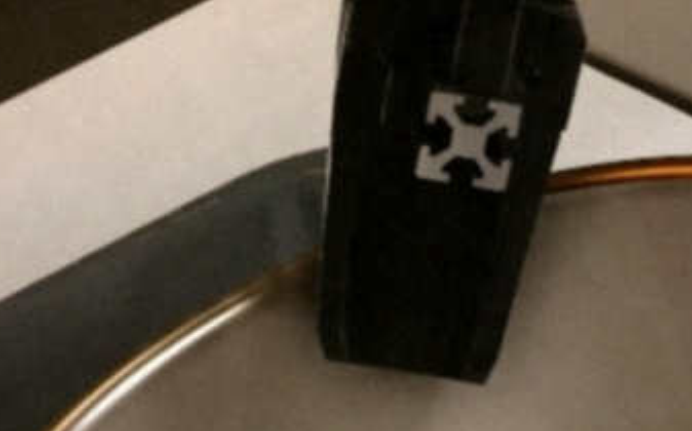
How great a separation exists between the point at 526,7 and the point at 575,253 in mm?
41

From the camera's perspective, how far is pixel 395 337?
1.239 ft

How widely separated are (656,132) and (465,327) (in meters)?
0.229

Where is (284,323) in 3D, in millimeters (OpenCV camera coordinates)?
(-8, 13, 384)

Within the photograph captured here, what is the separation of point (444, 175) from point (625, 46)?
0.617 metres

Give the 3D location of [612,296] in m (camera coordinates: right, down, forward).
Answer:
(0.033, 0.010, 0.385)

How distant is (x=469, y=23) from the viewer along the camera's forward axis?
328 mm

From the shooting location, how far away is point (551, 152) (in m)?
0.360

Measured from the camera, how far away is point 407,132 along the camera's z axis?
1.162ft

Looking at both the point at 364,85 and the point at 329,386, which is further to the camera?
the point at 329,386

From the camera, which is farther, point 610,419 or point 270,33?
point 270,33

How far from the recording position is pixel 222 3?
747mm

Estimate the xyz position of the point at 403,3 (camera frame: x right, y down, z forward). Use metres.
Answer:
(0.007, -0.024, 0.355)

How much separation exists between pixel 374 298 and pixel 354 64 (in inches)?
1.32

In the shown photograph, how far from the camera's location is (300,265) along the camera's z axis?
385 mm

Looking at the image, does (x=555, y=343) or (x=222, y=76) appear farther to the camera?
(x=222, y=76)

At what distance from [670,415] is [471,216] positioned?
4.0cm

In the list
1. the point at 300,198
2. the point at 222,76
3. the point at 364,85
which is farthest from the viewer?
the point at 222,76

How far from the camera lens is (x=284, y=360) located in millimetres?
386

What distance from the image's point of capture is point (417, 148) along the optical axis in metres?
0.334

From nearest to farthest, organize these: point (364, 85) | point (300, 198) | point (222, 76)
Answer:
point (364, 85) → point (300, 198) → point (222, 76)

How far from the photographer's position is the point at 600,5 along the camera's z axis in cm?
97.7

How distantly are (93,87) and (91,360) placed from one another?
0.390ft
